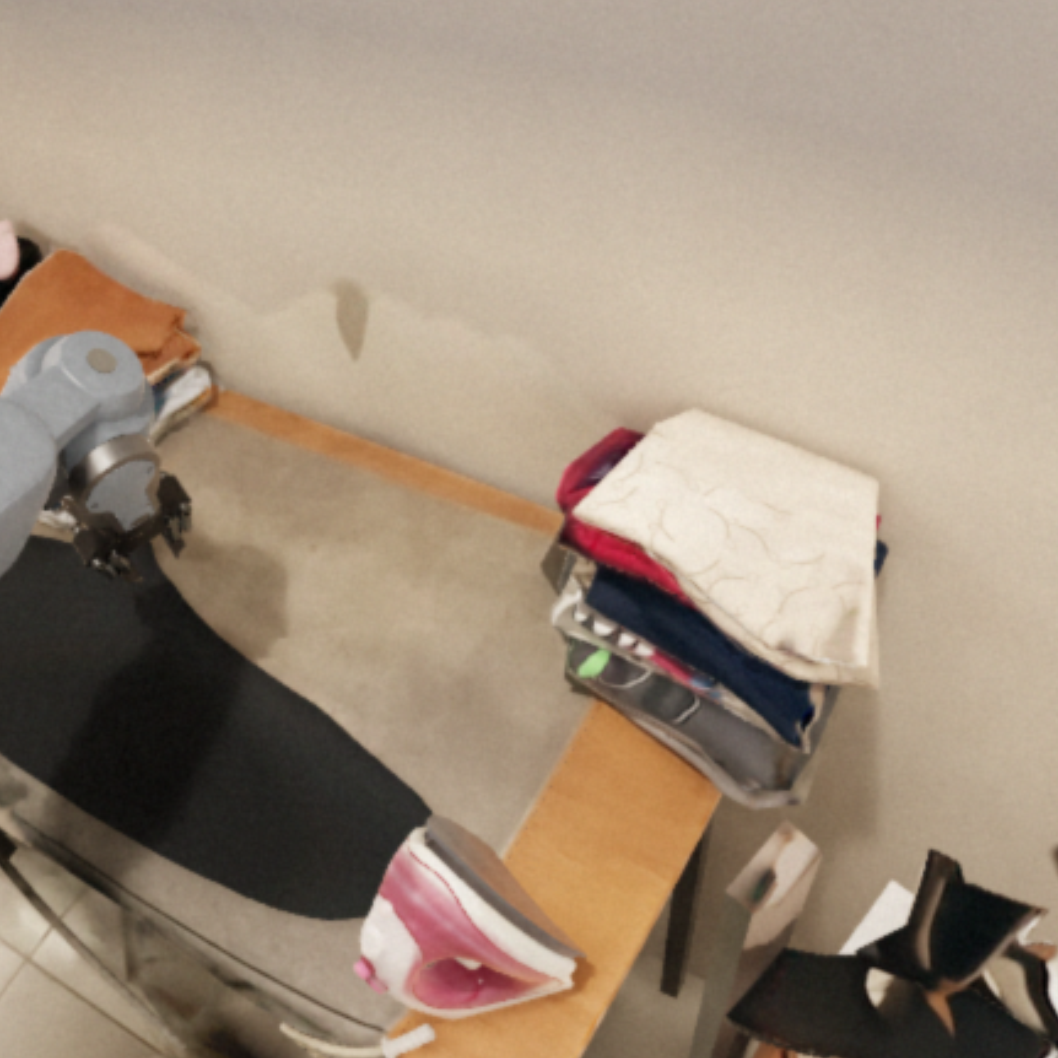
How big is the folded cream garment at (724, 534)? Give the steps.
Actual size ≈ 19.8 cm
Endpoints: (596, 484), (875, 593)
Apparent size = √((875 - 596)² + (593 - 484)²) = 300 px
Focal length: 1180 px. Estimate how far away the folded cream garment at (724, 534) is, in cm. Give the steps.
Distance = focal length × actual size / apparent size = 1180 × 19.8 / 300 = 77.9 cm
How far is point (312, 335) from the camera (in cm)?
99.3
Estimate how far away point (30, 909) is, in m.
1.82
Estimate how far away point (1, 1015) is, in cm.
171.3
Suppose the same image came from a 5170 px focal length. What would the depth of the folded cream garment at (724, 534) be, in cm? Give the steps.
Distance = focal length × actual size / apparent size = 5170 × 19.8 / 300 = 341.2 cm
